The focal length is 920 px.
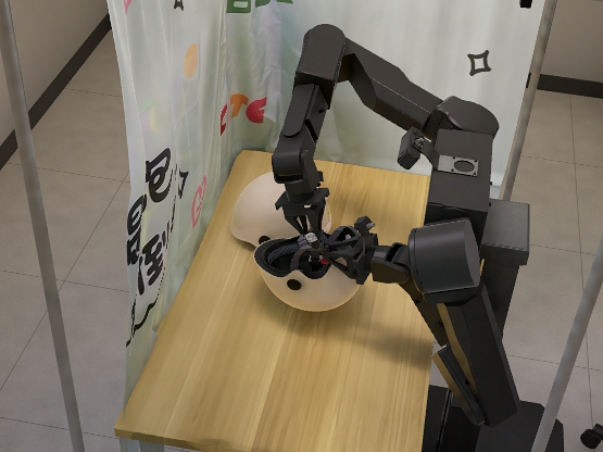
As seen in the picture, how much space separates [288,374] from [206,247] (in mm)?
452

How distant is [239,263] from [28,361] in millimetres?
1058

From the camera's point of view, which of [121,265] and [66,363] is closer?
[66,363]

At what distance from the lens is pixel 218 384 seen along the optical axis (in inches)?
75.79

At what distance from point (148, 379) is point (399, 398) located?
0.524 metres

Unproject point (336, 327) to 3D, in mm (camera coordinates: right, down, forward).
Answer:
(78, 228, 2067)

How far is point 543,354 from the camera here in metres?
3.043

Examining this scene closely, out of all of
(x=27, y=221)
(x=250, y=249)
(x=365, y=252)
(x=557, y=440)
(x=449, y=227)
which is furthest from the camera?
(x=27, y=221)

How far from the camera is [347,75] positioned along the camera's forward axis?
206.3 cm

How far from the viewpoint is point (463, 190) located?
1.708m

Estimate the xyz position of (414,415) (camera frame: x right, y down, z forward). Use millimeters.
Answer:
(232, 389, 1881)

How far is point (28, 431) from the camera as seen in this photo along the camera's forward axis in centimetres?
271.8

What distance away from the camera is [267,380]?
1.937 m

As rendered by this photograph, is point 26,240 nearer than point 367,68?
No

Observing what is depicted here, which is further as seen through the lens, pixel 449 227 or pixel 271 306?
pixel 271 306

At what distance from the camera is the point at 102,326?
120.46 inches

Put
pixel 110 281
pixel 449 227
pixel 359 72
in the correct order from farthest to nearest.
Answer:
pixel 110 281 → pixel 359 72 → pixel 449 227

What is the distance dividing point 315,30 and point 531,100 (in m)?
0.697

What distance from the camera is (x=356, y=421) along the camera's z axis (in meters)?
1.864

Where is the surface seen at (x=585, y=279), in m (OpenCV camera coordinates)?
(1.038, 0.197, 3.344)

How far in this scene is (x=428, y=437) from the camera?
2.452 metres

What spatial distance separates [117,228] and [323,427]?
1.803m

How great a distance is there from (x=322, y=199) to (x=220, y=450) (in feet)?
1.760
